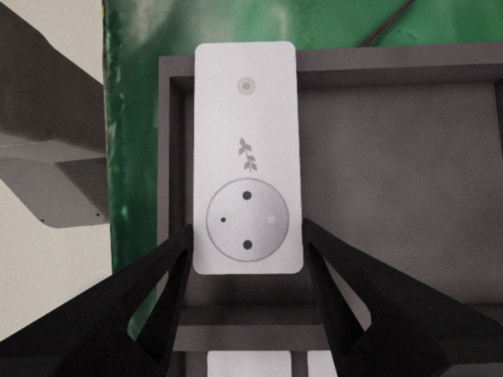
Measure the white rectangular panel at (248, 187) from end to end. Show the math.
Real size ~ 15.8 cm
Edge pixels: (248, 42), (248, 274)
Size in pixels = 274 - 42 = 232 px
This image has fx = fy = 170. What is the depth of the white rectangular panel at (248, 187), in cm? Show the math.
Distance = focal length * real size / size in pixels = 170 * 15.8 / 232 = 11.6 cm
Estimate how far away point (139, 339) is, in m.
0.078
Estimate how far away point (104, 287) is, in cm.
5.5
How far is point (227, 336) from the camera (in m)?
0.127
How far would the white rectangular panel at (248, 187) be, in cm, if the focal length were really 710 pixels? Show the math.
Distance = focal length * real size / size in pixels = 710 * 15.8 / 232 = 48.4 cm
